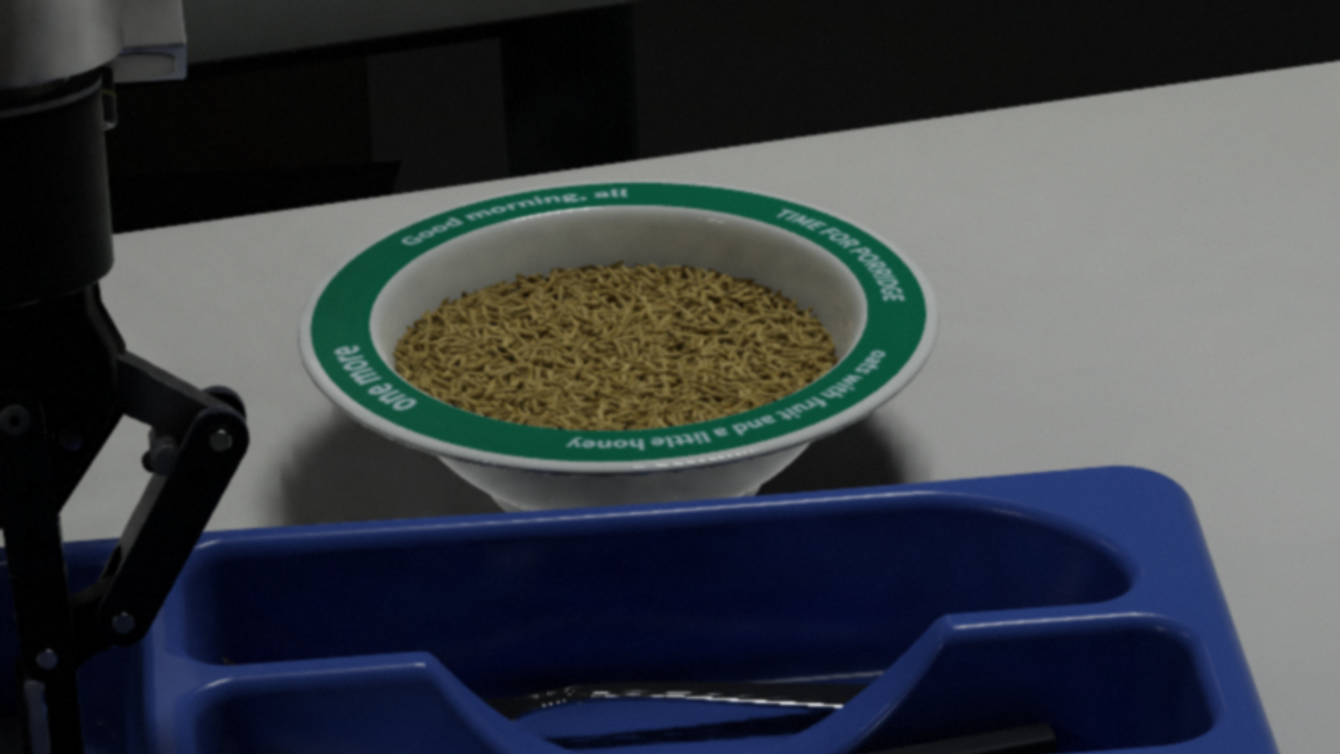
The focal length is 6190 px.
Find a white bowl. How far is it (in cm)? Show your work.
Position in the image: (689, 220)
Edges: (302, 362), (938, 321)
Span in pixels = sqrt((938 - 302)**2 + (362 - 321)**2) = 637 px
Physical span ~ 16.5 cm
Depth = focal length * physical span / span in pixels = 6190 * 16.5 / 637 = 160.3 cm
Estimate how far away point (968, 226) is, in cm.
177.0
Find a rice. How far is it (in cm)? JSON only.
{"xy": [611, 282], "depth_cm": 166.4}
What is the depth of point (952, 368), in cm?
169.5
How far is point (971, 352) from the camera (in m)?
1.703
